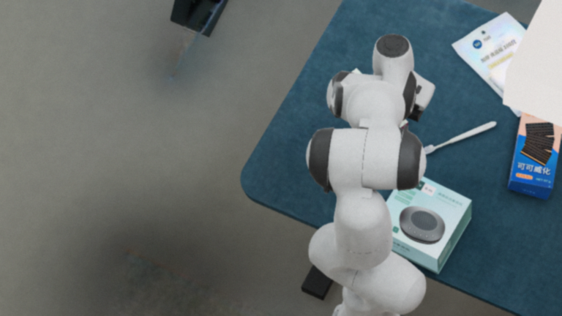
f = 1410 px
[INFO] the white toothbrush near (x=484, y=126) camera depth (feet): 11.0
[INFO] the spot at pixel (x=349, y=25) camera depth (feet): 11.6
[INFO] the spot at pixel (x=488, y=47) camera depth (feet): 11.3
